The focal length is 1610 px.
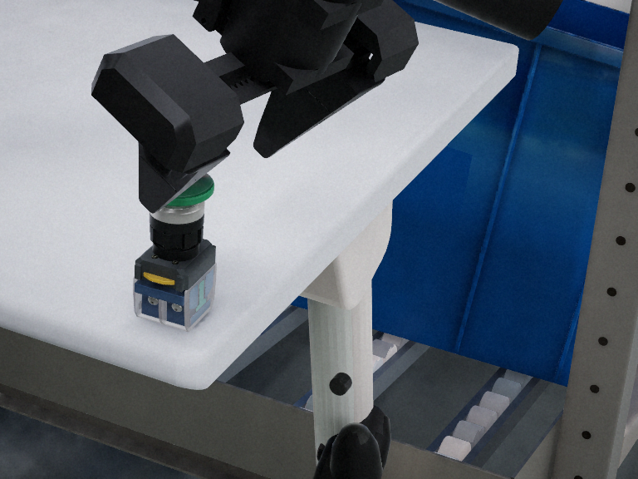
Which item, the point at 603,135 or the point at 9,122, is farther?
the point at 603,135

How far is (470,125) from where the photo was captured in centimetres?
162.8

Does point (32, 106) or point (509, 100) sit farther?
point (509, 100)

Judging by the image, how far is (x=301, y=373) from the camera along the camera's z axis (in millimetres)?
2268

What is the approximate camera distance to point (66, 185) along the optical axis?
1.01 m

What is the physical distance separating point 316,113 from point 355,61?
0.03m

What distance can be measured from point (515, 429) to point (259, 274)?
1.31 m

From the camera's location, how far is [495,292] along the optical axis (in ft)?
5.45

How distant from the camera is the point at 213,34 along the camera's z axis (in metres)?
1.24

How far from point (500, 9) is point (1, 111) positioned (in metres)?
0.48

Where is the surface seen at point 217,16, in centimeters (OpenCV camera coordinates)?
(-4.8, -10.4, 75.2)

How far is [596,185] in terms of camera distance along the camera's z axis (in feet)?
5.22

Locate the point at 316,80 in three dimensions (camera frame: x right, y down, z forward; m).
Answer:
(-0.001, -0.076, 0.766)

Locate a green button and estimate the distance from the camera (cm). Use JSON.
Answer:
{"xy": [169, 262], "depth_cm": 85.5}

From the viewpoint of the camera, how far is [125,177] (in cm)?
102.3

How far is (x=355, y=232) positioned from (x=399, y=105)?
164 millimetres

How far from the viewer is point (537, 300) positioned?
1.64m

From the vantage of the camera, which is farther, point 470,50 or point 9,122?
point 470,50
